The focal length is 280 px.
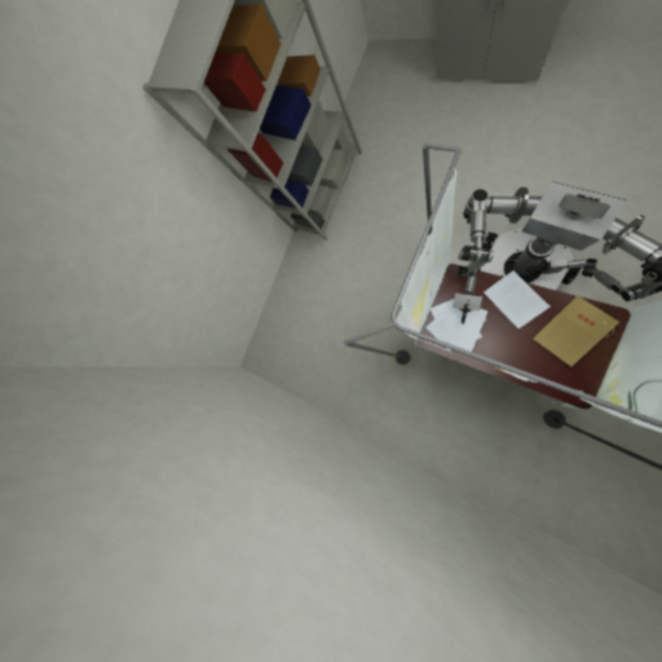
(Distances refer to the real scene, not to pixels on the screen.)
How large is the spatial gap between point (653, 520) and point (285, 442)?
101.67 inches

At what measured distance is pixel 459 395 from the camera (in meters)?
2.429

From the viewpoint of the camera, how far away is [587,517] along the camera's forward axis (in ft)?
6.697

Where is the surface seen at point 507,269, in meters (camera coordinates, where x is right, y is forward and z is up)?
(1.344, 2.130, 0.468)

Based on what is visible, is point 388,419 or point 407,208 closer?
point 388,419

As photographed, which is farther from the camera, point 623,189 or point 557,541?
point 623,189

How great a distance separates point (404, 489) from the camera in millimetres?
1902

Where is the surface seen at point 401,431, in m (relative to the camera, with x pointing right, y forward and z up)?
(0.646, 2.563, -0.918)

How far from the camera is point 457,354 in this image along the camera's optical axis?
1.799 meters

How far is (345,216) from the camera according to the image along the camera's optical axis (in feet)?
9.899

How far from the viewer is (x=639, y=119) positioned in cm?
220.8

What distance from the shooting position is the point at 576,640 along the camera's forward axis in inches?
46.72

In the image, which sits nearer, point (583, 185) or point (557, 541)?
point (557, 541)

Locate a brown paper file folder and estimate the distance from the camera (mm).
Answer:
(588,327), 1566 mm

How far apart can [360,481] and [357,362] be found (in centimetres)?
119.9

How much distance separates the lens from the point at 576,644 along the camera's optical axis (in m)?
1.166

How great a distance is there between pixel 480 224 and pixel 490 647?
1664 mm

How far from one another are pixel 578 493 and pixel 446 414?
102.1cm
